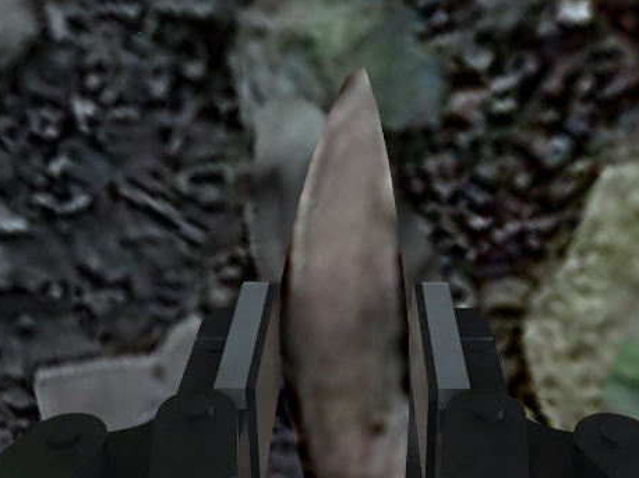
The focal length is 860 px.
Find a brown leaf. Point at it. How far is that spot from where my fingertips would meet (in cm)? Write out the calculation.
Where the fingertips would meet: pixel (345, 341), depth ≈ 16.8 cm
Brown leaf: pixel (324, 273), depth ≈ 16.7 cm
Ahead = object depth - fingertip depth = 16.7 - 16.8 = -0.1 cm
Right of the fingertips ≈ -0.4 cm
Down from the fingertips ≈ -1.3 cm
Straight-line distance = √(ahead² + right² + down²) = √((-0.1)² + (-0.4)² + (-1.3)²) = 1.4 cm
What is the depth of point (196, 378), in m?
0.145
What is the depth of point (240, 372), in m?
0.140
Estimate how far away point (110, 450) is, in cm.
12.9
